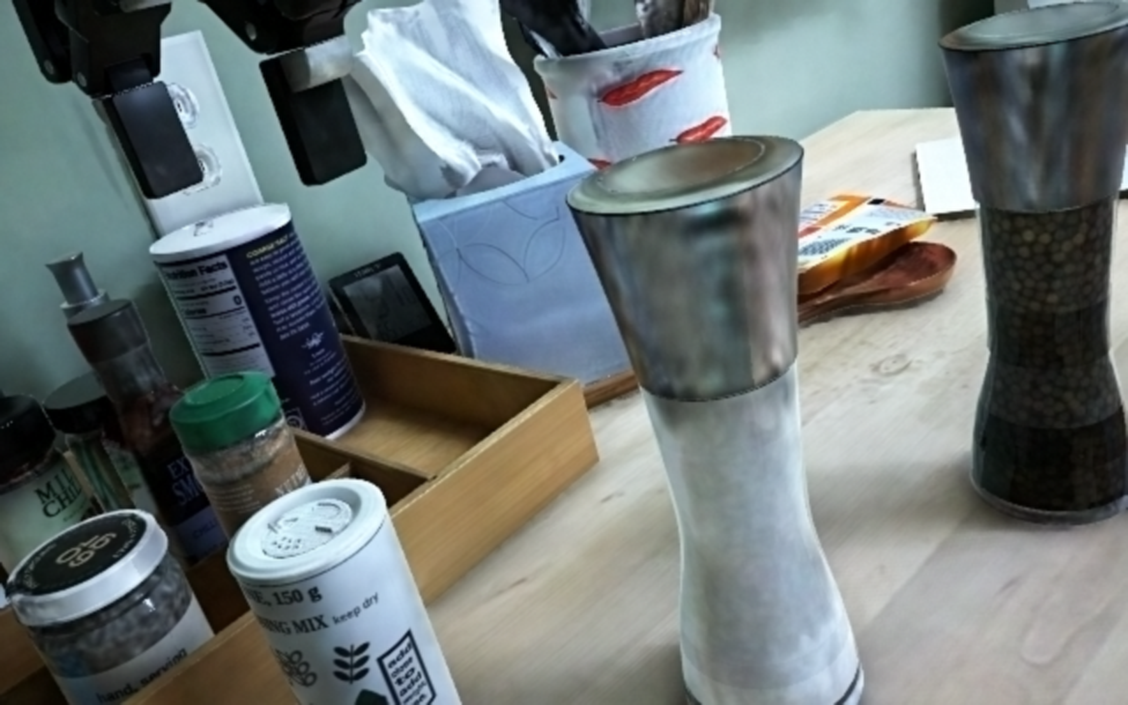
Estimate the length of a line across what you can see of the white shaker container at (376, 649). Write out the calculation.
Physical size ≈ 4.7 cm
Opposite edges: (266, 639), (414, 583)
Apparent size = √((414 - 266)² + (639 - 583)²) = 158 px
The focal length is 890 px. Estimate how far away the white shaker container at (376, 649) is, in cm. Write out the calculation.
Depth = focal length × physical size / apparent size = 890 × 4.7 / 158 = 26.5 cm
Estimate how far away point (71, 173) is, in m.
0.531
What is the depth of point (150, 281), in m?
0.569
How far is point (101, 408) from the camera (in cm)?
42.1
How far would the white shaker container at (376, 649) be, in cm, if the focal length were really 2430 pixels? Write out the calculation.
Depth = focal length × physical size / apparent size = 2430 × 4.7 / 158 = 72.3 cm
